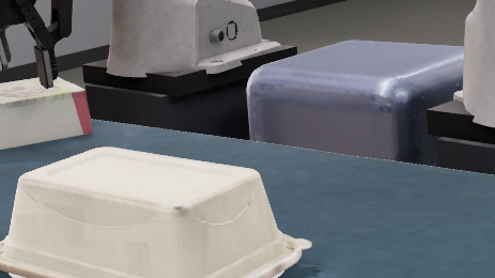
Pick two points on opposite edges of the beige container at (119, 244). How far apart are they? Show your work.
Real size ≈ 17.6 cm
Opposite edges: (13, 206), (291, 249)
Size in the image = √((291 - 13)² + (249 - 206)²) = 281 px
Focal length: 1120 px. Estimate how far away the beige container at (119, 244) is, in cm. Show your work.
Distance from the camera = focal length × real size / size in the image = 1120 × 17.6 / 281 = 70.1 cm
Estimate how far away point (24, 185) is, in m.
0.712
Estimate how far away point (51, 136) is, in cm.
107.7
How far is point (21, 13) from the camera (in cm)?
100.7
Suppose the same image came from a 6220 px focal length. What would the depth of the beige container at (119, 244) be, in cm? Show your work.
Distance from the camera = focal length × real size / size in the image = 6220 × 17.6 / 281 = 389.6 cm
